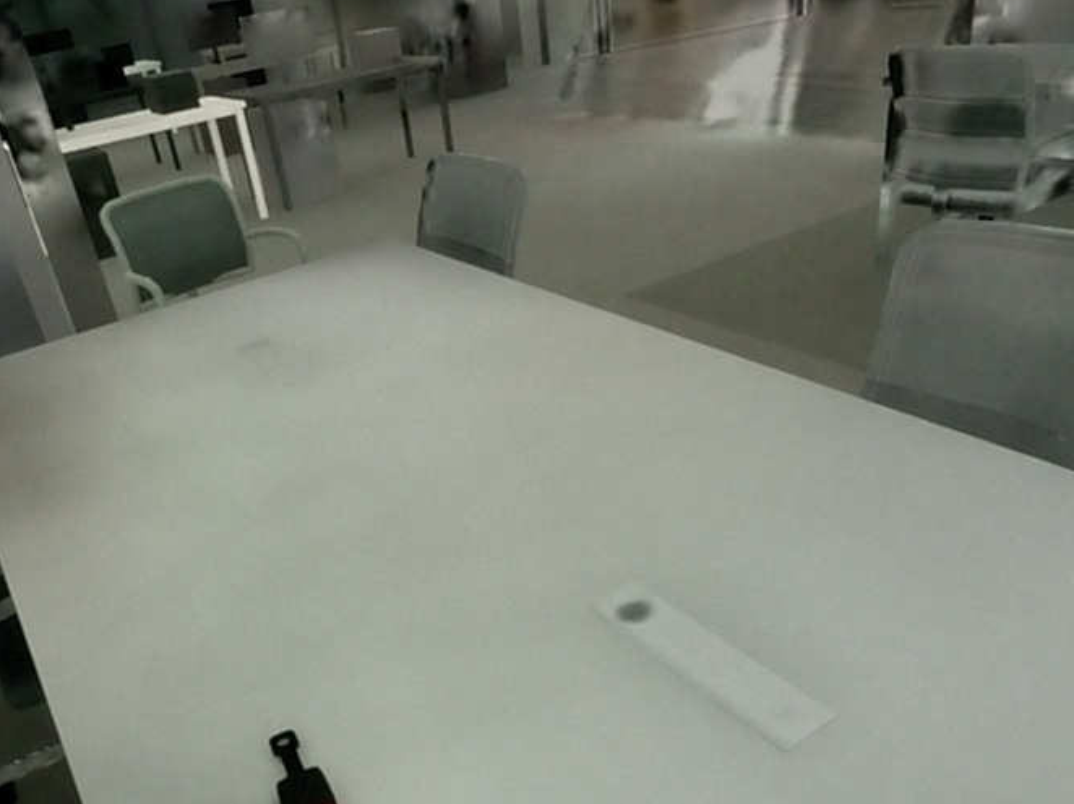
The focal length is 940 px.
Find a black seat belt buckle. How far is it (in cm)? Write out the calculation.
Location: (304, 793)
Edges: (277, 795), (324, 776)
Size in the image = √((324 − 277)² + (795 − 776)²) = 51 px
Real size ≈ 4.7 cm
Distance = focal length × real size / size in the image = 940 × 4.7 / 51 = 86.6 cm
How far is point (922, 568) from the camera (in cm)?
108.9
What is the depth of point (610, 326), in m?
1.857
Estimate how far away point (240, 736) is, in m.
1.009
